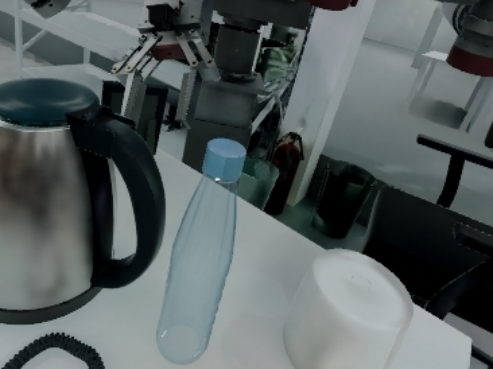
grip width for the light blue bottle at (175, 330) = 2 inches
estimated depth of the white paper roll at (356, 345) = 12 inches
the black bin at (332, 220) depth = 72 inches
the office chair at (457, 274) depth = 39 inches
longest side of the black bin at (332, 220) = 16 inches
